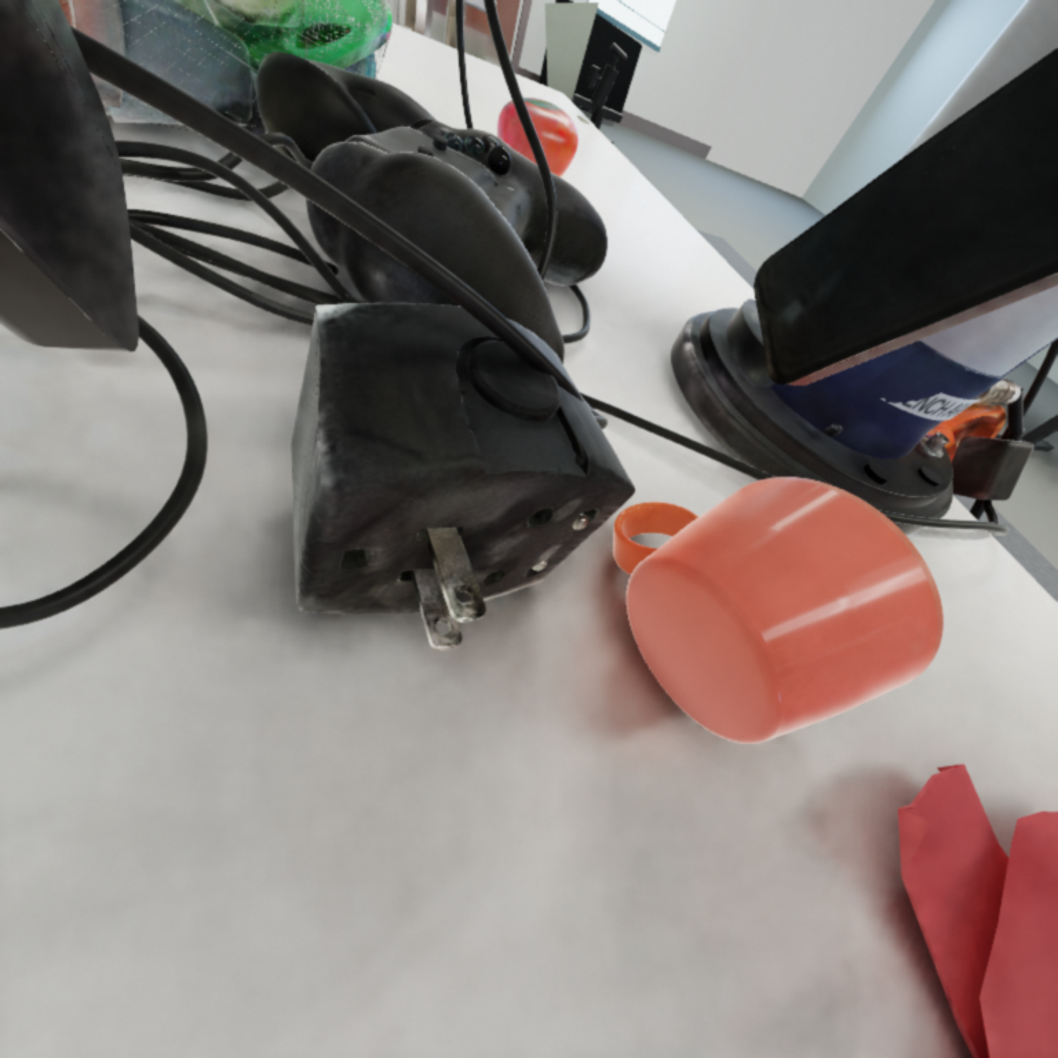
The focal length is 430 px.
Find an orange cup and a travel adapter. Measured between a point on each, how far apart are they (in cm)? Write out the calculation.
Orange cup: at (719, 604), depth ≈ 8.3 cm
Travel adapter: at (466, 515), depth ≈ 7.6 cm
Gap in the image plane ≈ 5.1 cm
Depth gap = 8.3 − 7.6 = 0.7 cm
Straight-line distance = √(gap in the image plane² + depth gap²) = √(5.1² + 0.7²) = 5.1 cm
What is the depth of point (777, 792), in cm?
10.8
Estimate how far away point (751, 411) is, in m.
0.19
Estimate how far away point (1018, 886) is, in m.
0.10
